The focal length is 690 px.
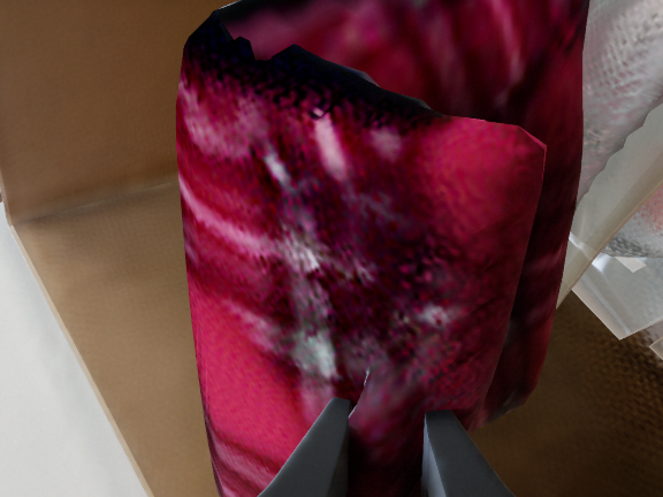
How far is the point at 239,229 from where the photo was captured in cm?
10.9

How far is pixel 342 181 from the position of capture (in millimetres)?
96

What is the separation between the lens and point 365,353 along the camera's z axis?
102mm

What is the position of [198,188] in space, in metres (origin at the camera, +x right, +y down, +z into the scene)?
(-0.021, -0.010, 0.111)

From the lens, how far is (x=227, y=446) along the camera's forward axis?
0.461 feet

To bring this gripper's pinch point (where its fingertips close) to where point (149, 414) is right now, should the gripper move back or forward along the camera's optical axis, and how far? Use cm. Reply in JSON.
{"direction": "forward", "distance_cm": 12.1}

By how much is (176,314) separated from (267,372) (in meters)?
0.157

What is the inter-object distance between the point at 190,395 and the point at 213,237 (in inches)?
5.71

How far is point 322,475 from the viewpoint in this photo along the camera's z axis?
0.270ft

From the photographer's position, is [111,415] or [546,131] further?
[111,415]

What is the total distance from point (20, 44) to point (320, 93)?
0.181m

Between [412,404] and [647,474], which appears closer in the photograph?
[412,404]

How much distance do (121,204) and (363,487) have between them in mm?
236

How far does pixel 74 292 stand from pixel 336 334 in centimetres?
19.2

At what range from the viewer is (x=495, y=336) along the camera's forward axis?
10.0 centimetres

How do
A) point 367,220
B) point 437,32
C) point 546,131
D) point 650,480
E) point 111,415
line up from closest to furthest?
1. point 367,220
2. point 437,32
3. point 546,131
4. point 111,415
5. point 650,480

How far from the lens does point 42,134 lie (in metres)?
0.267

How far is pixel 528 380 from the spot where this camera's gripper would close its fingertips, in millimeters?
100

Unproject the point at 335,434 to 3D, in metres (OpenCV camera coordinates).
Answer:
(0.001, 0.026, 0.095)

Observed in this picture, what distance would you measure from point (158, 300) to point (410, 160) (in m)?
0.199

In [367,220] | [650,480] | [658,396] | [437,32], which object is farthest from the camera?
[658,396]

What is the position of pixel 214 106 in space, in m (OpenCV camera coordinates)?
(-0.018, -0.021, 0.105)

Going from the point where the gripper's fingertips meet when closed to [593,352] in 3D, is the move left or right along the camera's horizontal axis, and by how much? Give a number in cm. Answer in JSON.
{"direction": "right", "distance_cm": 10.5}

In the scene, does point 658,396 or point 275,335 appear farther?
point 658,396

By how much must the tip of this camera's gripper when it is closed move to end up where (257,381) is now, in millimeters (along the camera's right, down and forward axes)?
(-23, -6, 7)

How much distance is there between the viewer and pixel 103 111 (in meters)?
0.275

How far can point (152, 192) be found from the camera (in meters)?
0.315
